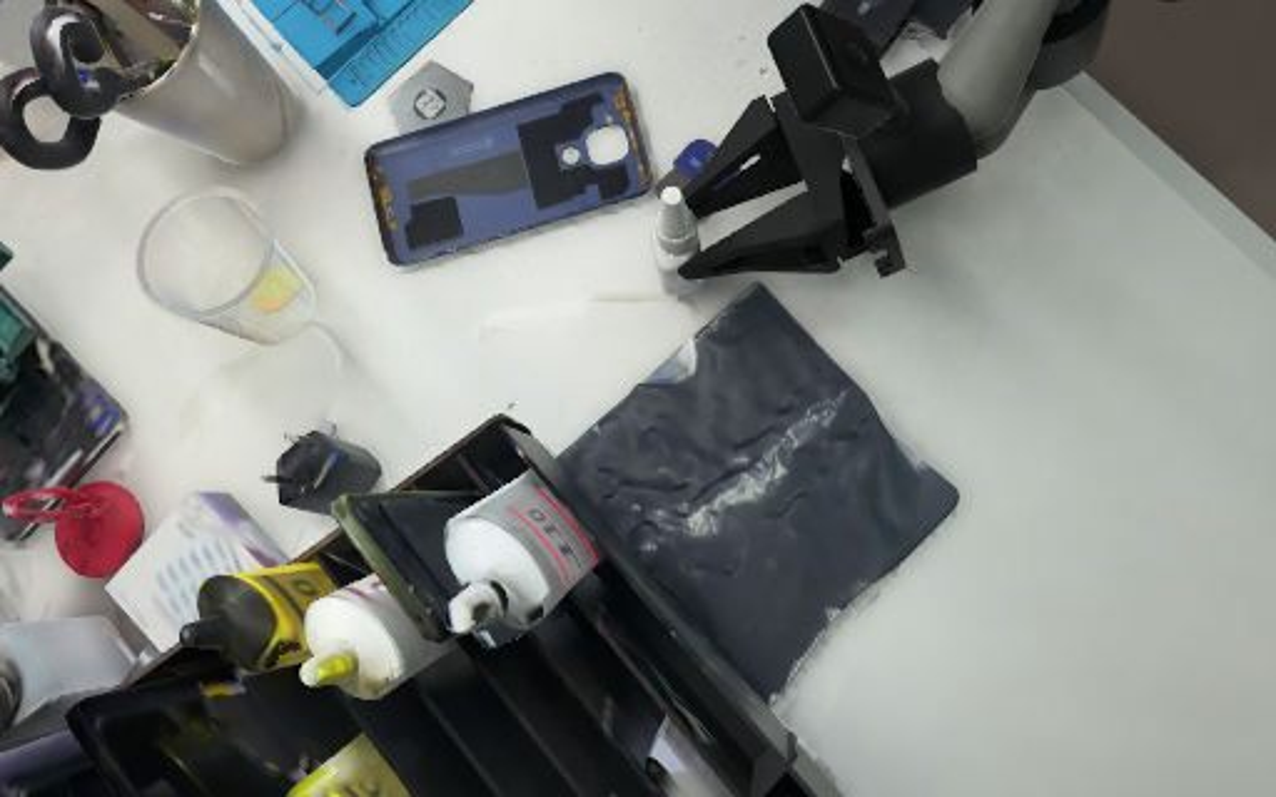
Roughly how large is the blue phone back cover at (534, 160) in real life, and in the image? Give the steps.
Physical span: about 16.2 cm
Edge pixels: (374, 208), (640, 129)
Span in pixels = sqrt((640 - 374)^2 + (208 - 129)^2) = 277 px
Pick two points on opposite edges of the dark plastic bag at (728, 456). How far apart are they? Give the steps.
Physical span: about 16.0 cm
Edge pixels: (651, 373), (859, 595)
Span in pixels = sqrt((859 - 651)^2 + (595 - 373)^2) = 304 px
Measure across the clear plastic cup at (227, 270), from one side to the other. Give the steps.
Physical span: about 6.8 cm
Edge pixels: (211, 326), (249, 197)
Span in pixels = sqrt((249 - 211)^2 + (326 - 197)^2) = 134 px
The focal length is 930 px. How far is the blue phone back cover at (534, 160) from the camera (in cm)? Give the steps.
Depth = focal length * physical span / span in pixels = 930 * 16.2 / 277 = 54.4 cm
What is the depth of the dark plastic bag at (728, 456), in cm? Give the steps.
Depth = focal length * physical span / span in pixels = 930 * 16.0 / 304 = 48.9 cm
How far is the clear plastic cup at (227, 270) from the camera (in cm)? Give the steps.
Depth = focal length * physical span / span in pixels = 930 * 6.8 / 134 = 47.2 cm
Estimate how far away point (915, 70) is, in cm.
41.8
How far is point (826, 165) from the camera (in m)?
0.418
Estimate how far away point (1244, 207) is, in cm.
122.1
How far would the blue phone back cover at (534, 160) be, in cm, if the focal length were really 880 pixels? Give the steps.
Depth = focal length * physical span / span in pixels = 880 * 16.2 / 277 = 51.5 cm
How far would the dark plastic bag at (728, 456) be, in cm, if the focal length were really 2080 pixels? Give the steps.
Depth = focal length * physical span / span in pixels = 2080 * 16.0 / 304 = 109.5 cm
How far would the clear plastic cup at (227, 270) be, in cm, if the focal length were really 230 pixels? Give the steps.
Depth = focal length * physical span / span in pixels = 230 * 6.8 / 134 = 11.7 cm
